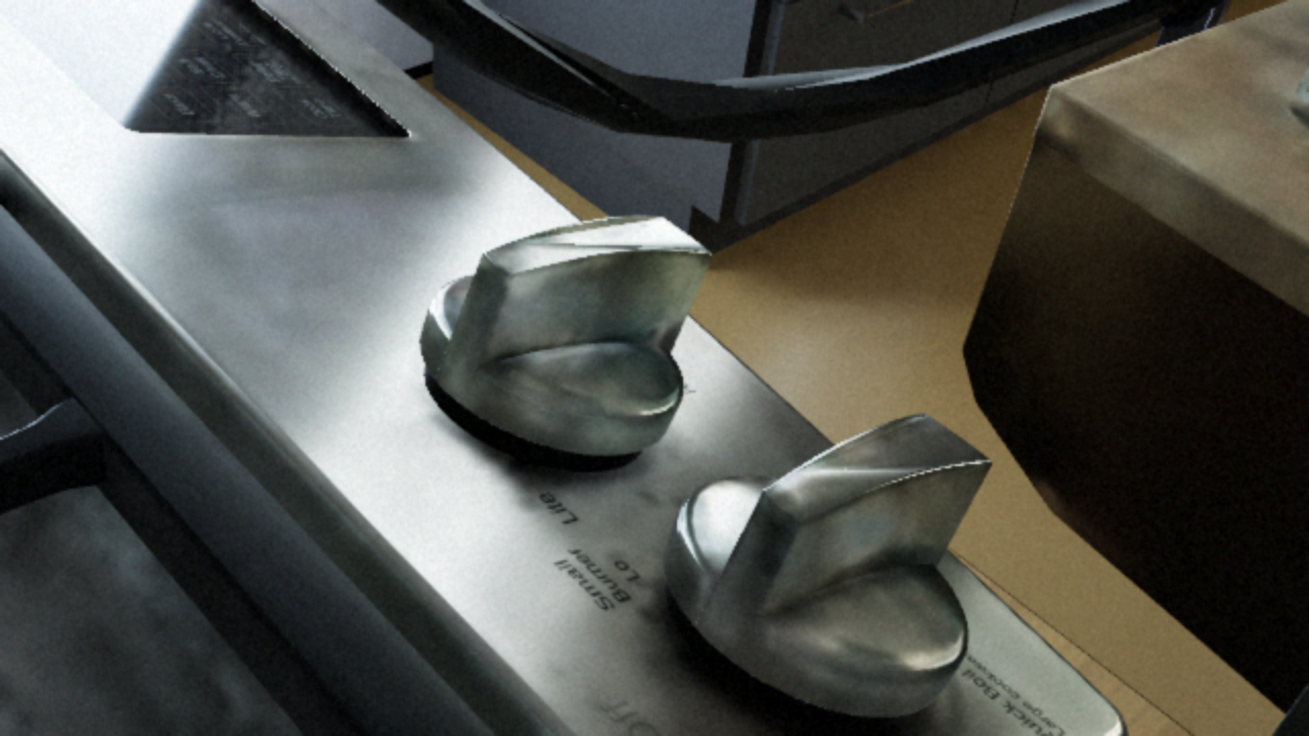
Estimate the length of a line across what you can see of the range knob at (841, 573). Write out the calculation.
True size ≈ 4.3 cm
Endpoints: (805, 462), (891, 723)
Size in pixels = sqrt((891 - 805)^2 + (723 - 462)^2) = 275 px
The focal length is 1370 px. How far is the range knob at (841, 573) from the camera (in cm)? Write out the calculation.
Distance = focal length * true size / size in pixels = 1370 * 4.3 / 275 = 21.4 cm
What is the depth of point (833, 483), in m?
0.206
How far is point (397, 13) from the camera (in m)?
0.091
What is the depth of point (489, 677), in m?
0.197
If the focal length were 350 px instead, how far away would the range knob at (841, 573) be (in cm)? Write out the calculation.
Distance = focal length * true size / size in pixels = 350 * 4.3 / 275 = 5.5 cm
